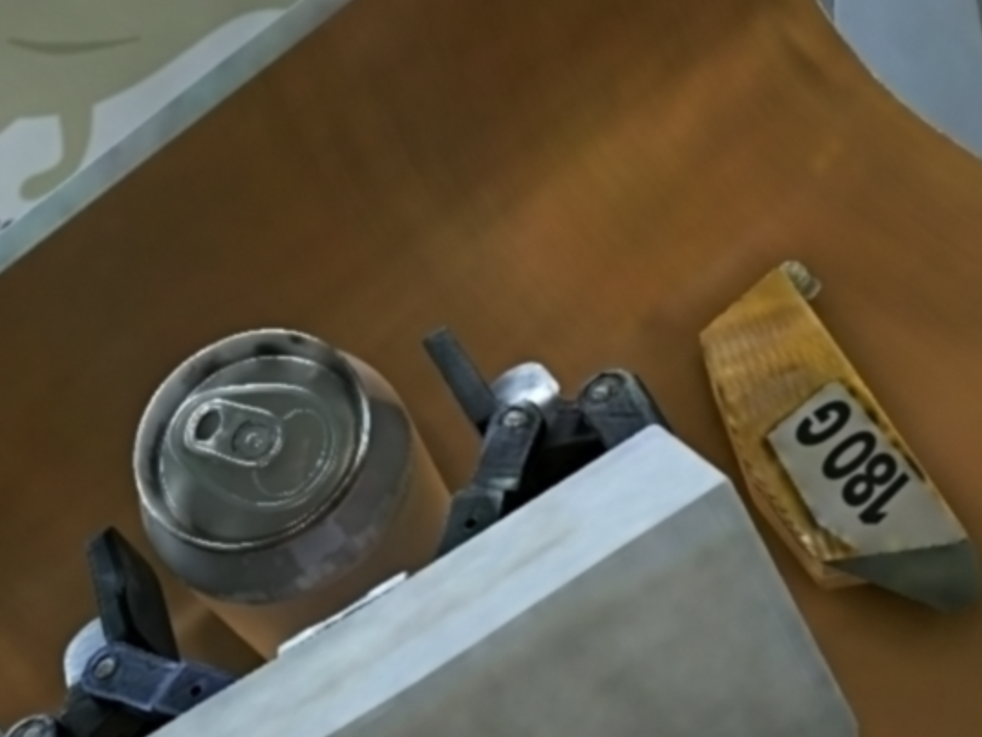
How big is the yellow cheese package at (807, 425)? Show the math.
True size ≈ 9.3 cm
Opposite edges: (734, 303), (909, 597)
Size in the image = √((909 - 734)² + (597 - 303)²) = 342 px
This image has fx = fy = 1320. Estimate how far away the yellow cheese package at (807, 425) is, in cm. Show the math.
Distance = focal length · true size / size in the image = 1320 · 9.3 / 342 = 35.9 cm
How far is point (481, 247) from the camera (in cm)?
41.7
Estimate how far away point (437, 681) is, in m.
0.123
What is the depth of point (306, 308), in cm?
39.9
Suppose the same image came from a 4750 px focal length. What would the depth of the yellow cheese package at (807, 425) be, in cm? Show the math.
Distance = focal length · true size / size in the image = 4750 · 9.3 / 342 = 129.2 cm
